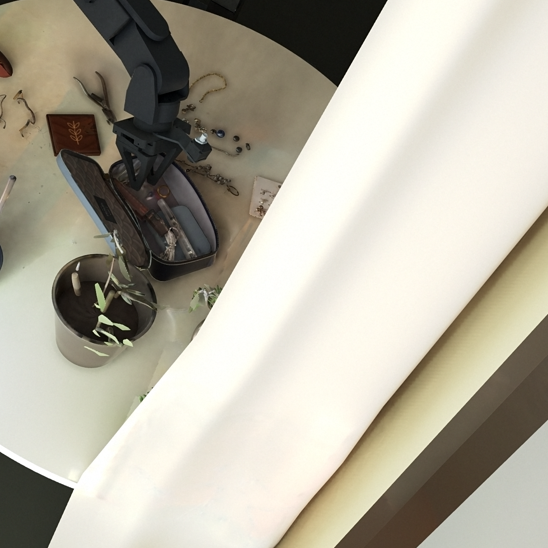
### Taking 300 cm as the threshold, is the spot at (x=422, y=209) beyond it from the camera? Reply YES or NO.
NO.

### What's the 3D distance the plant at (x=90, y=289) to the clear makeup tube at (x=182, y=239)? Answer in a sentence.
The clear makeup tube at (x=182, y=239) lies at a distance from the plant at (x=90, y=289) of about 20 cm.

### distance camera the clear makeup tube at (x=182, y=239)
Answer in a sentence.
The clear makeup tube at (x=182, y=239) lies at roughly 224 cm from the camera.

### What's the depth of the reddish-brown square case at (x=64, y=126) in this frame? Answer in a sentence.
The distance from the camera to the reddish-brown square case at (x=64, y=126) is 231 cm.

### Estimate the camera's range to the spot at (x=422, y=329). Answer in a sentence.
Measured from the camera, the spot at (x=422, y=329) is 159 cm away.

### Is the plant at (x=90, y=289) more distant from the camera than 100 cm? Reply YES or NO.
YES.

